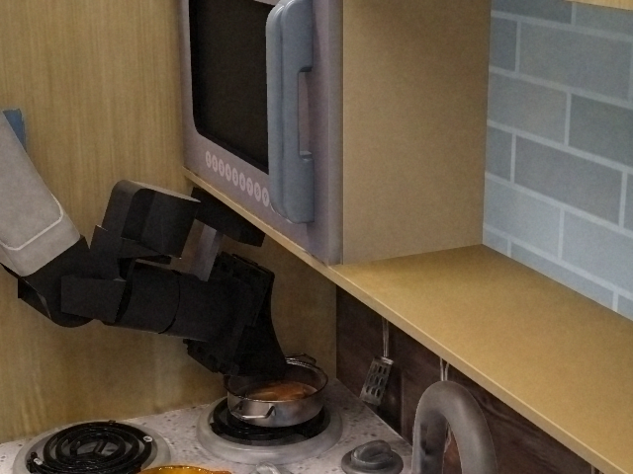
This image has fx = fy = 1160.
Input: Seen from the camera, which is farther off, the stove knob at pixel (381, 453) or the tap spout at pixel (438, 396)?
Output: stove knob
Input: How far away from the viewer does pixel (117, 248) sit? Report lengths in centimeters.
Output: 93.7
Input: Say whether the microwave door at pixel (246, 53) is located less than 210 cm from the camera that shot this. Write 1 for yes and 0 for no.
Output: 1
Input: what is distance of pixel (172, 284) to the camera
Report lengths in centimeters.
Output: 97.5
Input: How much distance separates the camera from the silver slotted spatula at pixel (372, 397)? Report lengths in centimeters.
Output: 104.7
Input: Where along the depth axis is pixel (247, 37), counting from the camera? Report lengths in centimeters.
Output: 88.2
